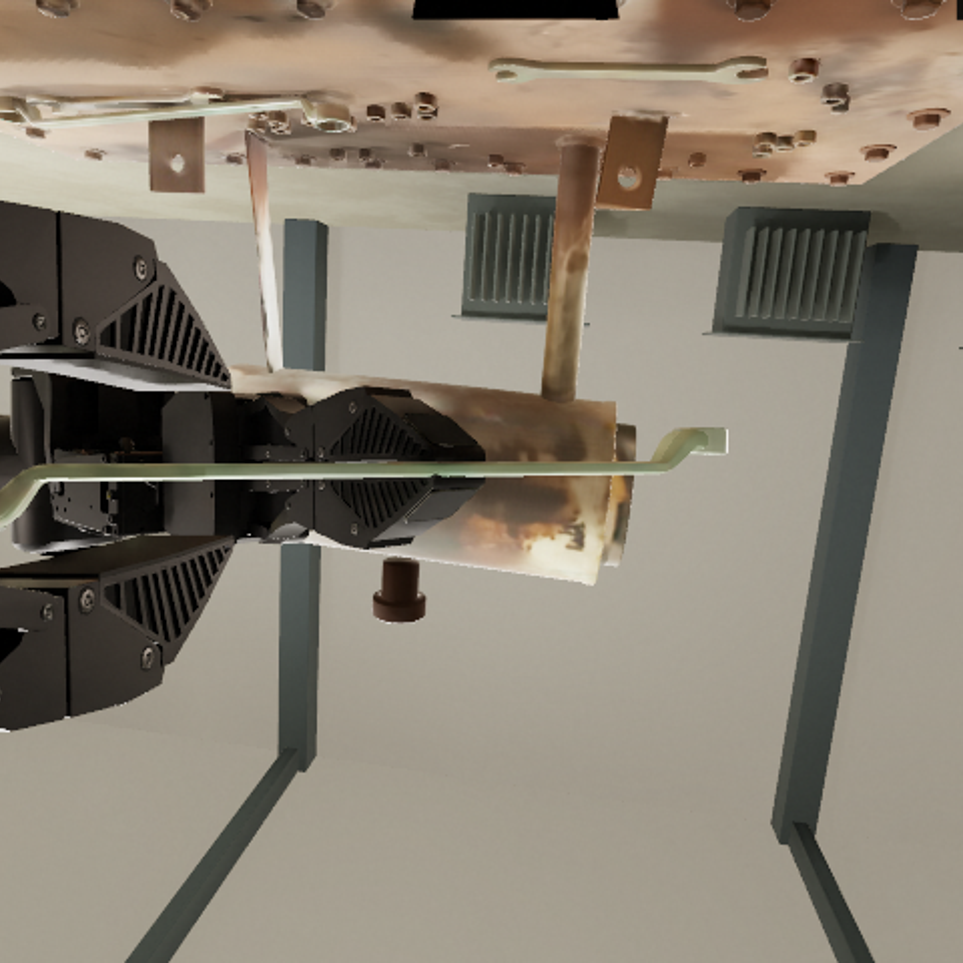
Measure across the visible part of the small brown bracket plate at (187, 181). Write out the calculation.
Physical size ~ 4.6 cm
Opposite edges: (148, 155), (204, 155)
Apparent size = 204 - 148 = 56 px
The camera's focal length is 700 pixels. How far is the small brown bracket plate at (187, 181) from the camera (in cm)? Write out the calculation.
Depth = focal length * physical size / apparent size = 700 * 4.6 / 56 = 57.5 cm
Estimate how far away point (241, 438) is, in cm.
33.8
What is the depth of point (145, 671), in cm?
15.5
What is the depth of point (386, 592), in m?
0.710
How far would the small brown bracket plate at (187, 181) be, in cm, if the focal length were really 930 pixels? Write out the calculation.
Depth = focal length * physical size / apparent size = 930 * 4.6 / 56 = 76.4 cm
